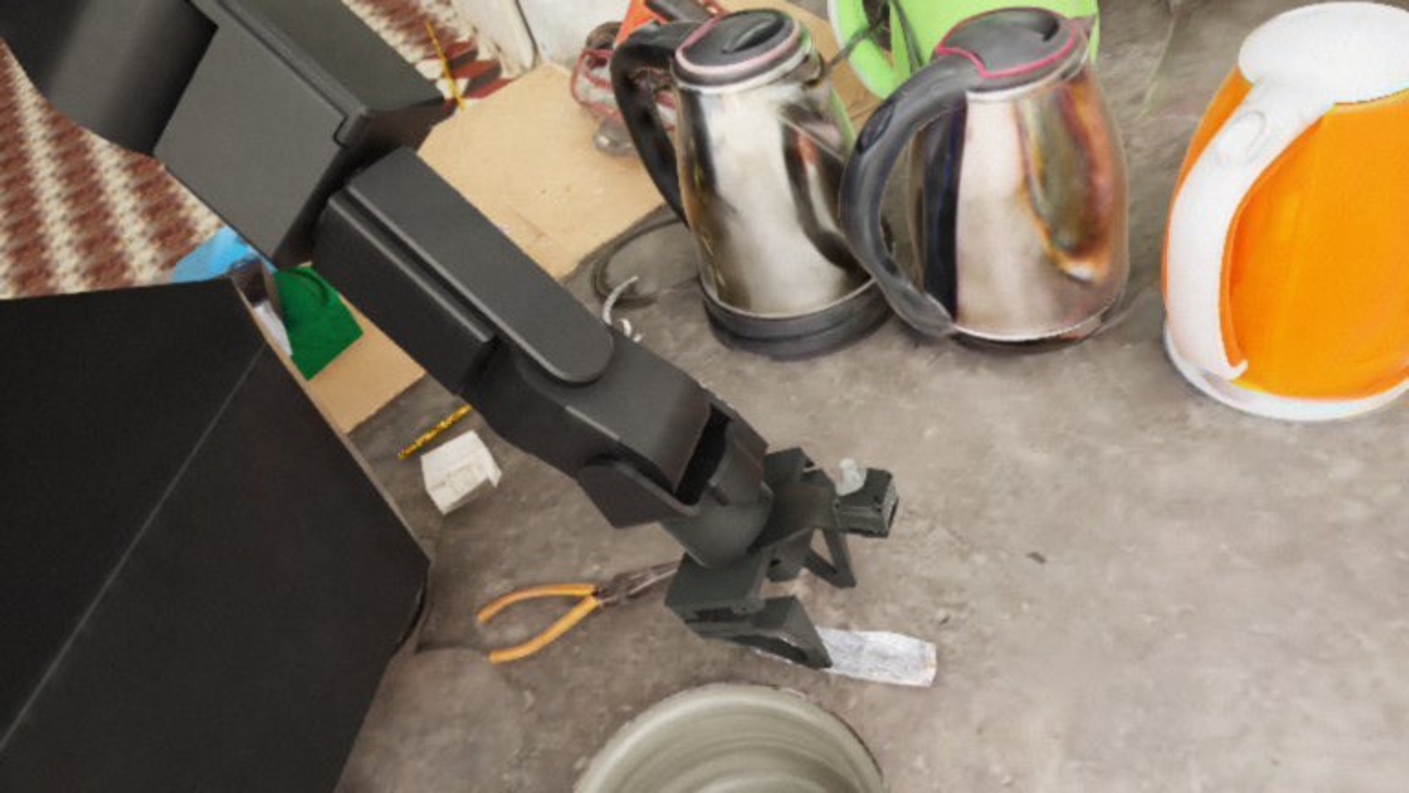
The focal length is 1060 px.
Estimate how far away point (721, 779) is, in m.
0.592
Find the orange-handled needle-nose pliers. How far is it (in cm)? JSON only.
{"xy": [606, 595], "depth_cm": 70.3}
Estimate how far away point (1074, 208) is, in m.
0.686
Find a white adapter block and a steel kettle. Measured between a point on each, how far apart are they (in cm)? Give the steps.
White adapter block: pixel (459, 465), depth ≈ 79.6 cm
Steel kettle: pixel (1020, 268), depth ≈ 71.1 cm
Difference across the image ≈ 42.0 cm
Depth difference = 79.6 − 71.1 = 8.5 cm
Straight-line distance = √(difference across the image² + depth difference²) = √(42.0² + 8.5²) = 42.9 cm
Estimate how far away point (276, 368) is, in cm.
58.2
